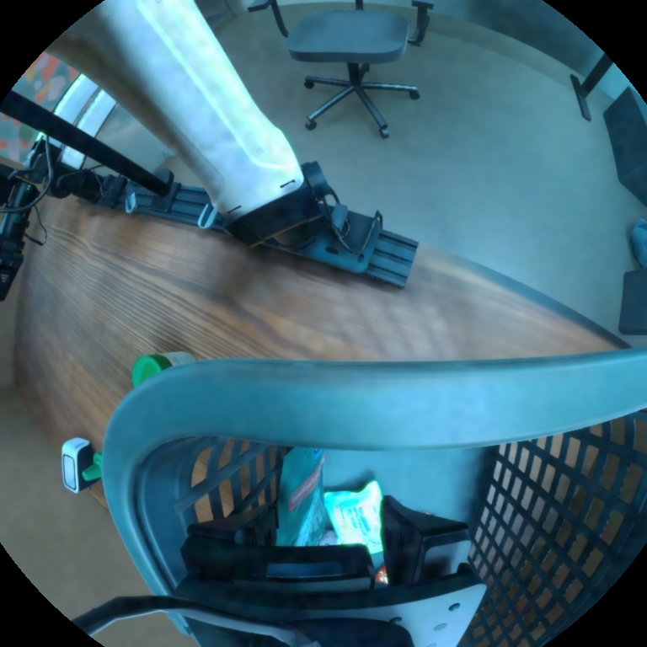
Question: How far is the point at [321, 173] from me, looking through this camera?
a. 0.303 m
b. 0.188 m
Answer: b. 0.188 m

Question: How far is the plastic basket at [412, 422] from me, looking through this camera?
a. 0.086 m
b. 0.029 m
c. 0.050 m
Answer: c. 0.050 m

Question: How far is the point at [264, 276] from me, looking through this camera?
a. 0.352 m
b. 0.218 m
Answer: a. 0.352 m

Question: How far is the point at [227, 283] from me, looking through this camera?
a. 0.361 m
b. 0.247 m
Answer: a. 0.361 m

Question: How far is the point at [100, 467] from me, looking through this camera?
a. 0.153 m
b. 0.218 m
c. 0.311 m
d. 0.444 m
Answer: b. 0.218 m

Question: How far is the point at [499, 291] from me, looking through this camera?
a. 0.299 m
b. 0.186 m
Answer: a. 0.299 m

